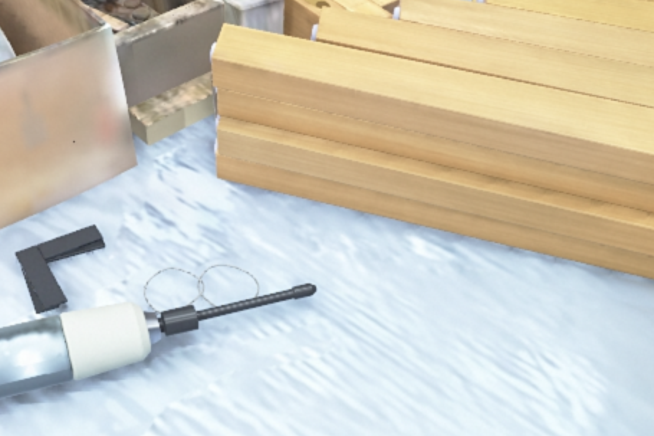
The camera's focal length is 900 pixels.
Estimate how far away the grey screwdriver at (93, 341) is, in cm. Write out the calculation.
Physical span ~ 4.1 cm
Edge pixels: (87, 309), (99, 373)
Span in pixels = sqrt((99 - 87)**2 + (373 - 309)**2) = 65 px
Distance from the camera = focal length * physical span / span in pixels = 900 * 4.1 / 65 = 56.8 cm
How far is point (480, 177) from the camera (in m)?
0.66
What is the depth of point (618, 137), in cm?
61.2
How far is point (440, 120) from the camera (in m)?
0.63
